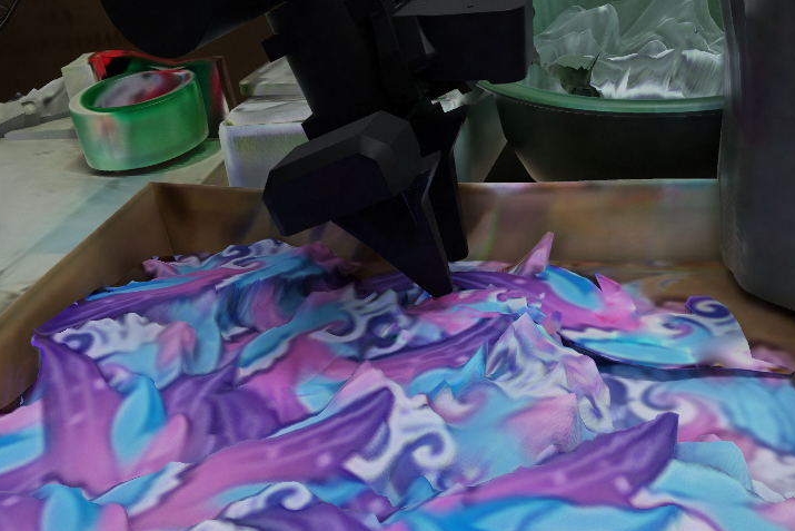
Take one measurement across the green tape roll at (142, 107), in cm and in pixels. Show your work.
True size ≈ 13.6 cm
Edges: (71, 118), (232, 89)
Size in pixels = √((232 − 71)² + (118 − 89)²) = 164 px
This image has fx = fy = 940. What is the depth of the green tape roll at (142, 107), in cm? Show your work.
Depth = focal length × true size ÷ size in pixels = 940 × 13.6 ÷ 164 = 78.0 cm
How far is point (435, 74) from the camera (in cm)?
41.5
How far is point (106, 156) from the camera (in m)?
0.764
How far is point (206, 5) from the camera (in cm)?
34.8
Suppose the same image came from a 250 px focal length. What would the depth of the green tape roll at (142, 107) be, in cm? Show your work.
Depth = focal length × true size ÷ size in pixels = 250 × 13.6 ÷ 164 = 20.7 cm
